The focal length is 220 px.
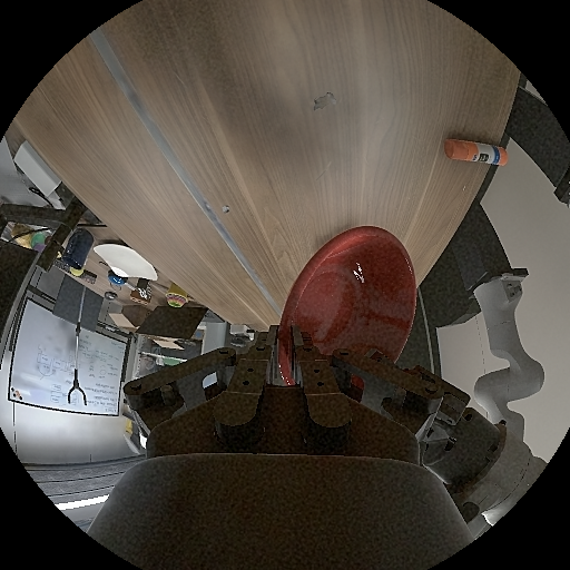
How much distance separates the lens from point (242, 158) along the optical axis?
25.7cm

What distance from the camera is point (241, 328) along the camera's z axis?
0.975 metres

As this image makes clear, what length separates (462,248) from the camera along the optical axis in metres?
0.596

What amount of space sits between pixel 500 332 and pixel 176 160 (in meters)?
0.871

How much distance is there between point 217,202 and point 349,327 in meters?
0.276

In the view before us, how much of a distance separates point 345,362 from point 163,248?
0.490 metres

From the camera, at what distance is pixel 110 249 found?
52.5 centimetres

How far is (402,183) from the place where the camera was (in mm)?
271

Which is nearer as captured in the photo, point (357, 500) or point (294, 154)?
point (357, 500)

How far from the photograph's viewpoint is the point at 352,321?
0.779 feet

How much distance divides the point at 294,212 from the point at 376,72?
24.9cm

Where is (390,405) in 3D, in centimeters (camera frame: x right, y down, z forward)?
(4.1, 4.7, 7.0)

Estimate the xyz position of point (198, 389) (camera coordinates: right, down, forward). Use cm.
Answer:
(-3.8, 4.6, 8.4)

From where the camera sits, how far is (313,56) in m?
0.131

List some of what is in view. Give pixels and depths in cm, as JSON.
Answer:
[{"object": "glue stick", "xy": [477, 154], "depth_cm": 16.8}]

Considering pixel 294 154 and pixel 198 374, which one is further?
pixel 294 154

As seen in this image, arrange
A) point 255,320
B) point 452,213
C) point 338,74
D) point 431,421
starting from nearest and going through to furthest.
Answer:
point 431,421, point 338,74, point 452,213, point 255,320

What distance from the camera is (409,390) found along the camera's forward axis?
68mm
